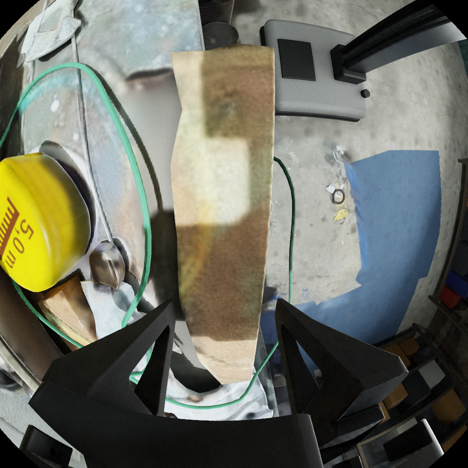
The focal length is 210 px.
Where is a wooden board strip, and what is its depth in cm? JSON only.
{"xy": [215, 302], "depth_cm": 10.5}
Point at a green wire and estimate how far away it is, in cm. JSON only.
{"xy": [124, 321], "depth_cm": 10.0}
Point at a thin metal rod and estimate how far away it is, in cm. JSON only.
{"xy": [83, 131], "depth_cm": 8.1}
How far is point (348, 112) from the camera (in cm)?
72.7
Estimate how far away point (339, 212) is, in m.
1.087
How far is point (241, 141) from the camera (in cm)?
7.7
